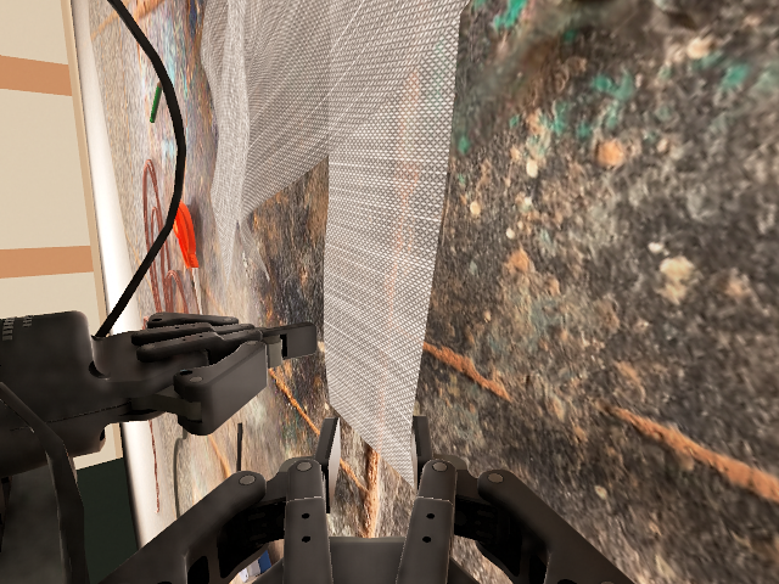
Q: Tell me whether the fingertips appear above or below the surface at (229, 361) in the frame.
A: The fingertips appear below the surface at (229, 361) in the frame.
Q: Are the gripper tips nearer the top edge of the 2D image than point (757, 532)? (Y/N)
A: Y.
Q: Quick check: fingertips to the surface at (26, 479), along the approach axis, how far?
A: 3.8 centimetres in the pointing direction.
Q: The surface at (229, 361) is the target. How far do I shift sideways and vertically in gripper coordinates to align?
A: Move 7.7 centimetres left and 2.1 centimetres up.
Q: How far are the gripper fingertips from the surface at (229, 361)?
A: Around 8.7 centimetres to the surface at (229, 361).
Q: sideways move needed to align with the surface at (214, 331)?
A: From here, 9.9 centimetres left.
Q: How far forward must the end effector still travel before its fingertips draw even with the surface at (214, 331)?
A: Close to 7.5 centimetres.
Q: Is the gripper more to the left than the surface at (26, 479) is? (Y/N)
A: N
